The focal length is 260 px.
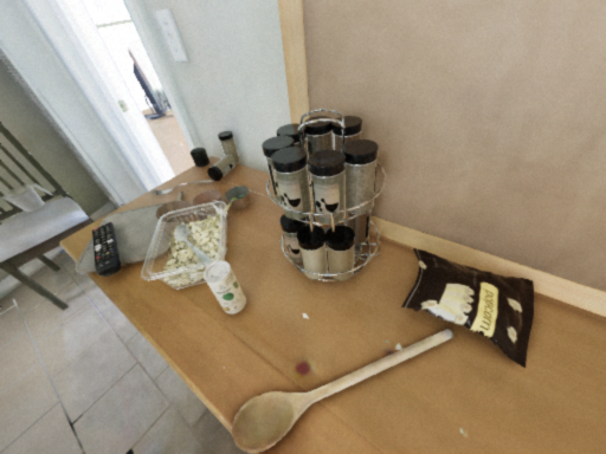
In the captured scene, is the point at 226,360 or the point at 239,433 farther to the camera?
the point at 226,360

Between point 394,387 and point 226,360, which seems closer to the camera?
point 394,387

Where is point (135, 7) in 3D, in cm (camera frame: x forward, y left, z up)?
(67.2, 44.0, 57.6)

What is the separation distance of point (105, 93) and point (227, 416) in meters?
1.608

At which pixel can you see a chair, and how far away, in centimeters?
[44, 226], 141.4 centimeters

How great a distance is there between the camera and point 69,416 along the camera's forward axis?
1.145 m

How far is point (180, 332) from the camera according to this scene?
41.5cm

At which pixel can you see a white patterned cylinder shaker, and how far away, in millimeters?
[218, 284], 373 millimeters

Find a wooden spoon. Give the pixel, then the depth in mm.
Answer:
(269, 414), 312 mm

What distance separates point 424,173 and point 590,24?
0.206 metres

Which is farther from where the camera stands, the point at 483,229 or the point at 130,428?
the point at 130,428

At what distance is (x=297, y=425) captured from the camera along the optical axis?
0.307 m

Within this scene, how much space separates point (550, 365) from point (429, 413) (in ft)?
0.557

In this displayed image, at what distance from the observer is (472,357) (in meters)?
0.338

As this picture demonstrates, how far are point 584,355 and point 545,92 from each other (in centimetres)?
32.6

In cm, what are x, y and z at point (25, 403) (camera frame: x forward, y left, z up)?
(121.2, 131.3, -83.7)

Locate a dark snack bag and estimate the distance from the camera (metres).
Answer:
[438,286], 0.365 metres

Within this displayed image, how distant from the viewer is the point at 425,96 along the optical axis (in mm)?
340

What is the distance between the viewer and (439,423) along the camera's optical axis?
292 mm

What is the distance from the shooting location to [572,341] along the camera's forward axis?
0.338m

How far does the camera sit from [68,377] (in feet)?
4.184
